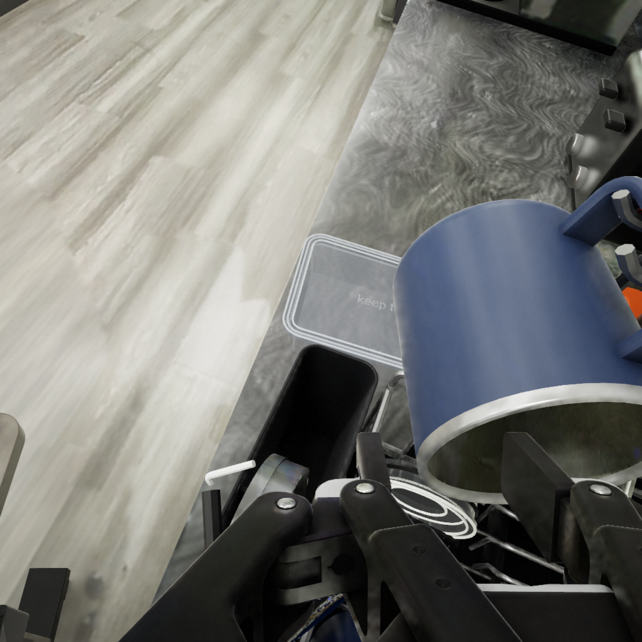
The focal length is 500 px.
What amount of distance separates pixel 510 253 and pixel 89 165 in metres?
1.91

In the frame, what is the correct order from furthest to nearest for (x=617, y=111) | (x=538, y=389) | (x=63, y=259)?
(x=63, y=259) > (x=617, y=111) > (x=538, y=389)

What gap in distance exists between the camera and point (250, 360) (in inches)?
56.47

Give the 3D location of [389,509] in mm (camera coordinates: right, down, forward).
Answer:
(15, 41, 108)

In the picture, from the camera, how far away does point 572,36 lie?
114.8 cm

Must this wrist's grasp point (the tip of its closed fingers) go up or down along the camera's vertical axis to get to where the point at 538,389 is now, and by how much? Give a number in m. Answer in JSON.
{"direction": "up", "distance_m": 0.025}

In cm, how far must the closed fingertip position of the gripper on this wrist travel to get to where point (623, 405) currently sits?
8.8

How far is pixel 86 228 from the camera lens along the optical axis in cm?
161.0

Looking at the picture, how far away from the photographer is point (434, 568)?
82 millimetres

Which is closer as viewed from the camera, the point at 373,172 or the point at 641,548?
the point at 641,548

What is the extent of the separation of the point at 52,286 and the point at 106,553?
78.2 centimetres

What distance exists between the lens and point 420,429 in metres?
0.18

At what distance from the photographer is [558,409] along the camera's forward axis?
0.728 ft

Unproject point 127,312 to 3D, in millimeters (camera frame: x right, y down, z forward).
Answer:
(-565, -25, 1454)

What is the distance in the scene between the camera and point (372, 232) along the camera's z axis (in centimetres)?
65.7

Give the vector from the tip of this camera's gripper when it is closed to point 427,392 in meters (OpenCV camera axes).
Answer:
(-0.001, -0.020, 0.012)

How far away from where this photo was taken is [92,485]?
3.813 ft

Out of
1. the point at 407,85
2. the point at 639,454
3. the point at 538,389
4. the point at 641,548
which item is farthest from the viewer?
the point at 407,85

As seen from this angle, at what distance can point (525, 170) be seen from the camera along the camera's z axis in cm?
81.2

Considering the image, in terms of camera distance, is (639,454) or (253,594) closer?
(253,594)

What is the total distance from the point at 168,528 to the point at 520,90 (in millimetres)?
1196

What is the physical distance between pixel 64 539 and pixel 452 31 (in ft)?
4.58

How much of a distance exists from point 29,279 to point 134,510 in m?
0.77

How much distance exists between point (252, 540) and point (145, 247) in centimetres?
163.4

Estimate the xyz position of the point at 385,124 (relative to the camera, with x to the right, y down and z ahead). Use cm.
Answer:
(10.5, -32.2, 81.6)

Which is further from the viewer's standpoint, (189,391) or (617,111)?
(189,391)

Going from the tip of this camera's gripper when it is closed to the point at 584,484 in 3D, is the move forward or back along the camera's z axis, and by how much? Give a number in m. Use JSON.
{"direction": "back", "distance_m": 0.046}
